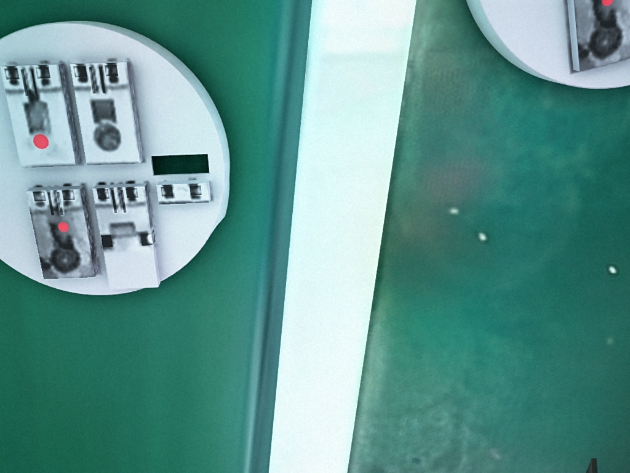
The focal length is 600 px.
Quick one: depth of the surface at (22, 45) in centimeters? Answer in JSON.
=> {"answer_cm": 21.2}
How far away does the surface at (133, 145) sit from the point where this was shot in centimeters? Answer in JSON.
=> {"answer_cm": 22.1}
Which has the larger distance to the camera, the white round disc at (67, 136) or the surface at (26, 351)? Answer in JSON.
=> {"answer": "surface at (26, 351)"}
Please tell me the depth of the surface at (69, 5) as seen from the camera. Report lengths in centimeters. Answer in JSON.
=> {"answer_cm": 22.3}
What's the depth of the surface at (418, 77) in this frame in centimeters? Answer in JSON.
=> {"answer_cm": 23.2}
